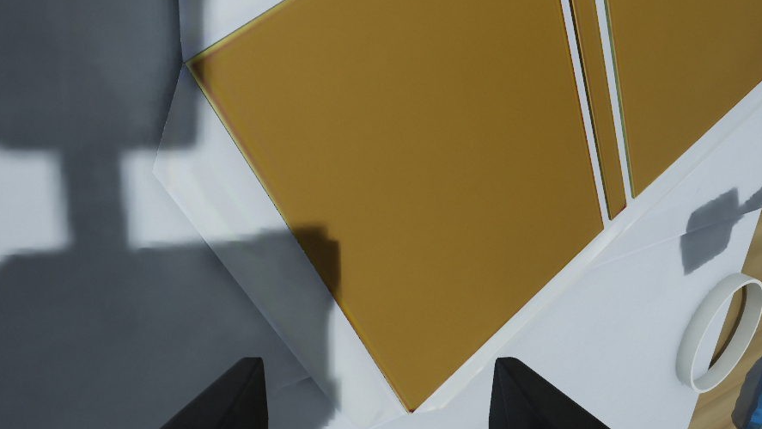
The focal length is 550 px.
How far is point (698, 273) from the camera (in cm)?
32.0
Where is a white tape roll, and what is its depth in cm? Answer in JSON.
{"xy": [730, 354], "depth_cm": 37.8}
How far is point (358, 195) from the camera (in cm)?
16.4
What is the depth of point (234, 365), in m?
0.074
